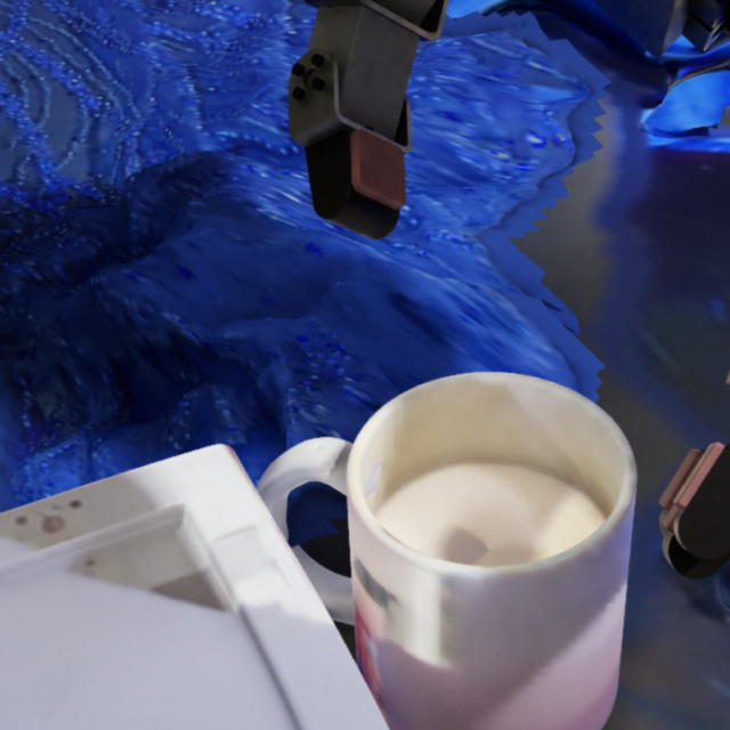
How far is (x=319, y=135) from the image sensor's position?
57.6 centimetres

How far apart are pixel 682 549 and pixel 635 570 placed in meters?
0.200

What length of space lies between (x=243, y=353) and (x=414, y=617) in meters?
0.165

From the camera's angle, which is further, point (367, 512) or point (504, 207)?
point (504, 207)

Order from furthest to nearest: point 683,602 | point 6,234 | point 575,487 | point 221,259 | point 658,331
point 6,234, point 658,331, point 221,259, point 683,602, point 575,487

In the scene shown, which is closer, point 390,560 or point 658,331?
point 390,560

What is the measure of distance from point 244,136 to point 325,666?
37.0cm

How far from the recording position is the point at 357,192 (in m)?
0.566

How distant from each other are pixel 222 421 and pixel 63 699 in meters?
0.172

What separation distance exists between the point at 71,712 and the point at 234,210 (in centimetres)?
27.0

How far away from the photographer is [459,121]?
2.761 ft

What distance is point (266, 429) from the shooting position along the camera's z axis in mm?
679

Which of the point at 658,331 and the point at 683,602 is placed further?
the point at 658,331

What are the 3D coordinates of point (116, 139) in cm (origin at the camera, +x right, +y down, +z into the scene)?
(-11.4, -10.3, 87.1)

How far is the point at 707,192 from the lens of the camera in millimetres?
842

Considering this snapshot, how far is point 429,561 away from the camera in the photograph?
1.804 feet

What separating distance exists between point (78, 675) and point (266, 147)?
35.9 centimetres

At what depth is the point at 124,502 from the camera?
1.907 feet

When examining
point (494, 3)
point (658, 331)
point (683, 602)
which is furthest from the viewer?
point (494, 3)

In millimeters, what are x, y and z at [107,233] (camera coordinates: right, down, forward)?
(-105, -54, 773)

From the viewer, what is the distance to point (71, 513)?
57.8 cm

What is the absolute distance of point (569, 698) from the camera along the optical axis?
59.3cm

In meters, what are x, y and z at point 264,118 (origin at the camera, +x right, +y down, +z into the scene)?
(-0.045, -0.110, 0.845)
